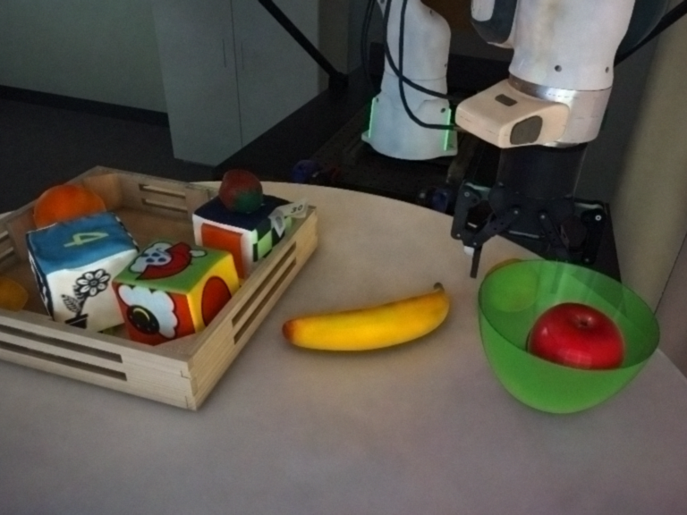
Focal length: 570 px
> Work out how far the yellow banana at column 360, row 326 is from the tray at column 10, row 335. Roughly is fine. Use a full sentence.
The 3D distance between the yellow banana at column 360, row 326 and the tray at column 10, row 335 comes to 12 inches.
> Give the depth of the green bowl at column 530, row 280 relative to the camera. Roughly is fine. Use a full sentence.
The green bowl at column 530, row 280 lies at roughly 22 inches from the camera.
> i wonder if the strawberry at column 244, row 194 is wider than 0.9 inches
yes
